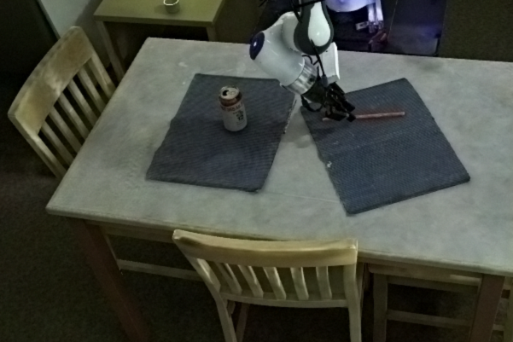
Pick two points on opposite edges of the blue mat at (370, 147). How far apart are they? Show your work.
True span ~ 32.9 cm
Endpoints: (324, 161), (439, 127)
Apparent span = sqrt((439 - 324)**2 + (161 - 127)**2) = 120 px
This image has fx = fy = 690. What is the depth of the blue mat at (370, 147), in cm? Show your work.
Distance = focal length * true span / apparent span = 690 * 32.9 / 120 = 189.2 cm
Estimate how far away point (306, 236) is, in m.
1.66
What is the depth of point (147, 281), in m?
2.54
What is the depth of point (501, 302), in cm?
234.3
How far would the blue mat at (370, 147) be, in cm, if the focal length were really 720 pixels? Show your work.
Distance = focal length * true span / apparent span = 720 * 32.9 / 120 = 197.4 cm
